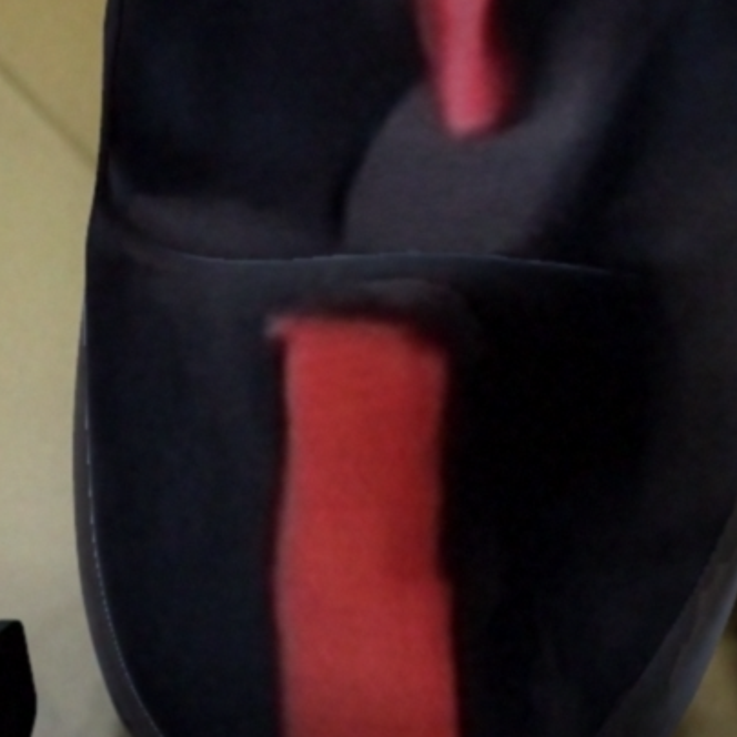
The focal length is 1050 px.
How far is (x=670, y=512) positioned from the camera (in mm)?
121

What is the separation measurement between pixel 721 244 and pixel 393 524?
54mm

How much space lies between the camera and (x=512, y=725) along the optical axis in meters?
0.116

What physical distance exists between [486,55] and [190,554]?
0.241ft

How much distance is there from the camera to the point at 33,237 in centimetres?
17.5

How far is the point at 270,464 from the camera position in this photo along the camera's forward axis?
11.2 centimetres

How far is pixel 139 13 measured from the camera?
147 millimetres

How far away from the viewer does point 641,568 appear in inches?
4.75

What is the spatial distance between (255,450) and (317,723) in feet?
0.098

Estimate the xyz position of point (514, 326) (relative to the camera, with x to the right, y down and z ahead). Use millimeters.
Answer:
(15, -4, 107)

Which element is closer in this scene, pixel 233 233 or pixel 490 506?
pixel 490 506

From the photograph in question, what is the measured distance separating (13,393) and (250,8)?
0.235 ft

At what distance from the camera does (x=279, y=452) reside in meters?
0.111

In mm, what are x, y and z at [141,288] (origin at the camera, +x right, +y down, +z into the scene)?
(-27, -10, 128)

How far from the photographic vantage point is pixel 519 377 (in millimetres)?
106

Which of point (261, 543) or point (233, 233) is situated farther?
point (233, 233)

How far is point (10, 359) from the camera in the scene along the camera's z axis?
170mm

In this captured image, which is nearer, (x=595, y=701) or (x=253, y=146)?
(x=595, y=701)

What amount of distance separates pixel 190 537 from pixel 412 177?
0.187ft

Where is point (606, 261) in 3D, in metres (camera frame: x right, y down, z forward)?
(0.029, -0.013, 0.127)
